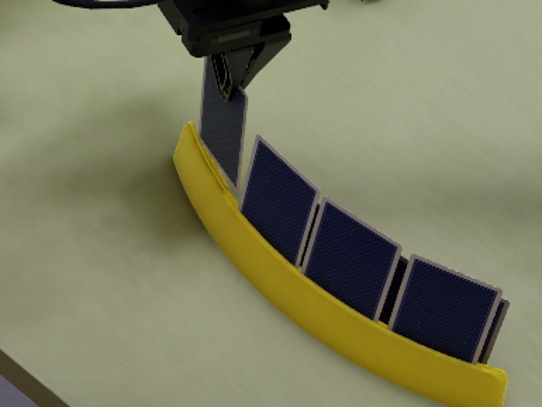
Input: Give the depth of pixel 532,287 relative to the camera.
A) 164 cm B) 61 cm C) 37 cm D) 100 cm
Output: A
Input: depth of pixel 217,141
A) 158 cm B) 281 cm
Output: A
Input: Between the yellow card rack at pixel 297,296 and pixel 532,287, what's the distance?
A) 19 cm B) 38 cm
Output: A
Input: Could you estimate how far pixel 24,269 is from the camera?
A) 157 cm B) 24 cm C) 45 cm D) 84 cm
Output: A
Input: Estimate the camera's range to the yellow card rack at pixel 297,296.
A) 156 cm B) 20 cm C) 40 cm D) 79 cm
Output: A
